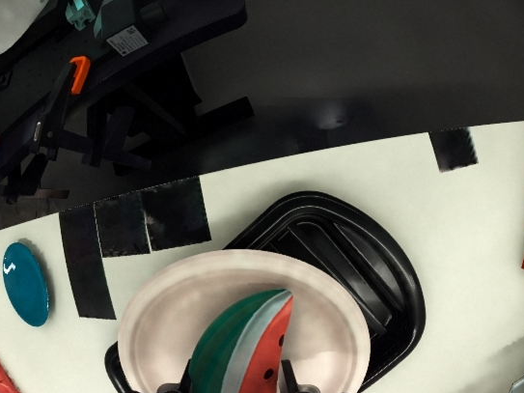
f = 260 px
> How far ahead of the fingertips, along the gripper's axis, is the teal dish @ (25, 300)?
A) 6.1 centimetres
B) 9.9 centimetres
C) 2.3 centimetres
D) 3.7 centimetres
A
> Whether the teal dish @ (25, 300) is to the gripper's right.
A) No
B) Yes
A
